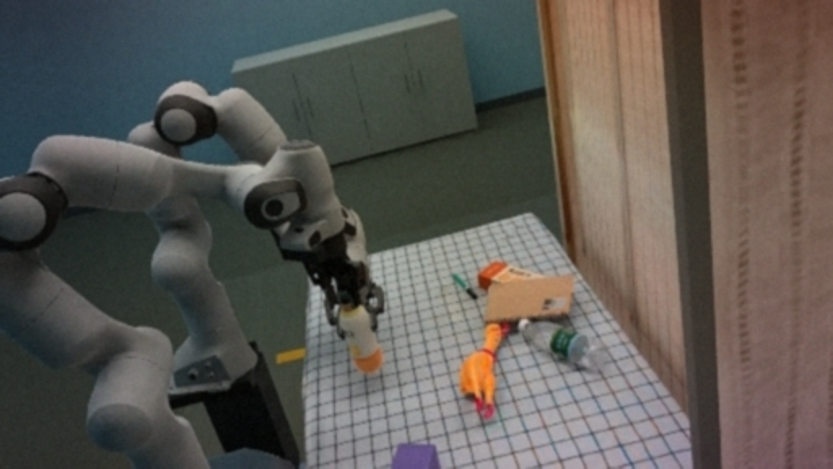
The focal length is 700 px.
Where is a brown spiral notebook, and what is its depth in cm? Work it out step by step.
Position in the image: (534, 306)
Endpoints: (486, 305), (570, 295)
Size in pixels = sqrt((570 - 486)^2 + (305 - 295)^2) = 85 px
Actual size: about 20.2 cm
Distance = focal length * actual size / size in pixels = 700 * 20.2 / 85 = 166.4 cm
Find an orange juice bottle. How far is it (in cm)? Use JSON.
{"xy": [358, 346], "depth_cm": 152.3}
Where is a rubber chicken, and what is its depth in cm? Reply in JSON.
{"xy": [475, 378], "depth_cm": 146.4}
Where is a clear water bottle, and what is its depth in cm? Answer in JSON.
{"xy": [580, 354], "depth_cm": 148.0}
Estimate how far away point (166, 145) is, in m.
1.470
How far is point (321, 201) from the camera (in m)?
1.276
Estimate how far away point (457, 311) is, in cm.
180.1
